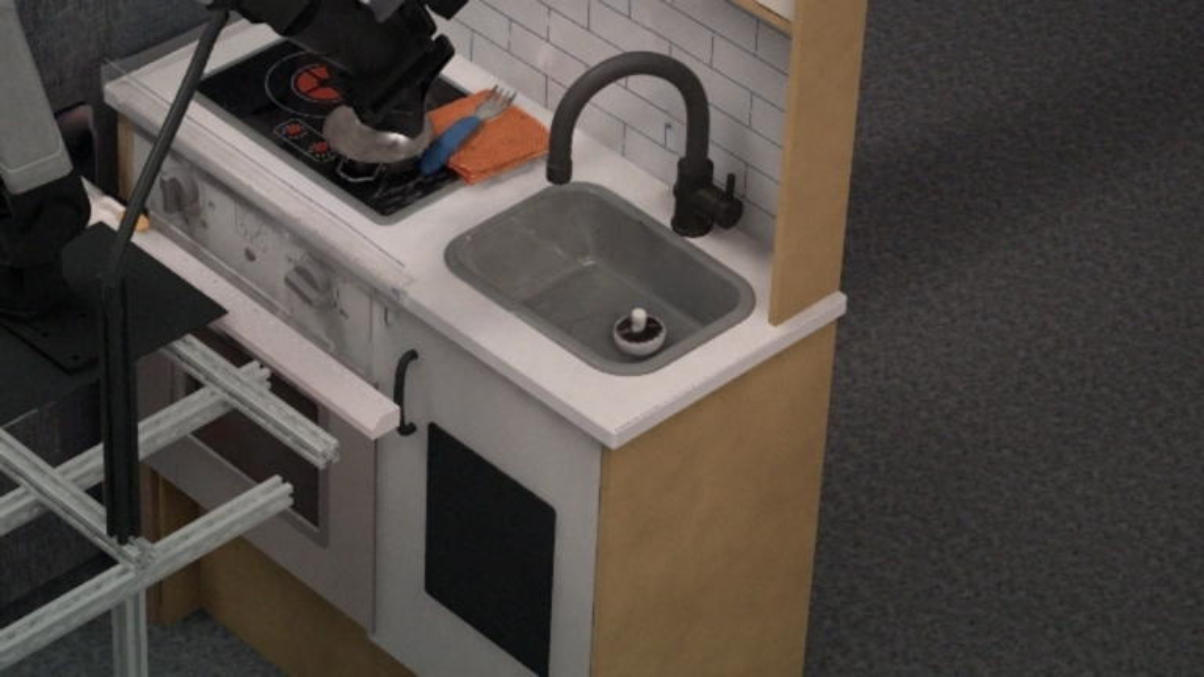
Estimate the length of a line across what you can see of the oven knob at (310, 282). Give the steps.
True span ~ 4.3 cm
Edge pixels: (294, 266), (329, 300)
Apparent span = sqrt((329 - 294)**2 + (300 - 266)**2) = 49 px
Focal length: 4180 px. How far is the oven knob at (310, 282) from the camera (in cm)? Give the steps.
Depth = focal length * true span / apparent span = 4180 * 4.3 / 49 = 366.8 cm
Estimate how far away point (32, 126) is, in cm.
337.8
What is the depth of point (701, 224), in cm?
363.6
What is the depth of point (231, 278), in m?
3.770
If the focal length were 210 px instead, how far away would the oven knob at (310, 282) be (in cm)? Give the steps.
Depth = focal length * true span / apparent span = 210 * 4.3 / 49 = 18.4 cm
